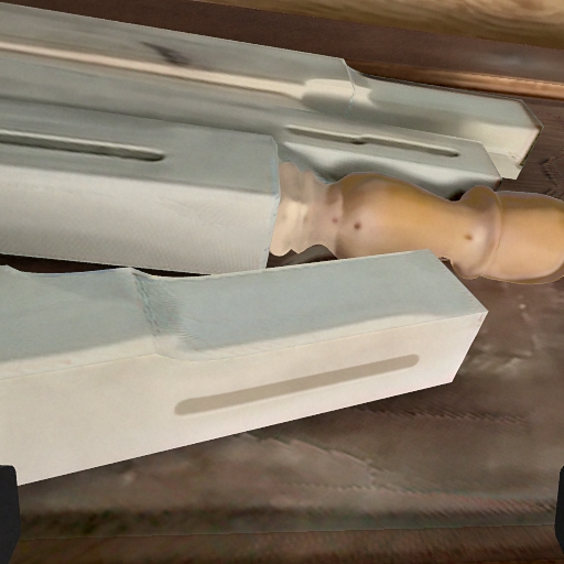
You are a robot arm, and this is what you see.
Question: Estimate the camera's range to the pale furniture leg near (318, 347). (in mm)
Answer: 247

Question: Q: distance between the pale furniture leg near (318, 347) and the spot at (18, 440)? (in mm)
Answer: 127

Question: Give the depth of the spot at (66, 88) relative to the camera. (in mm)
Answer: 365

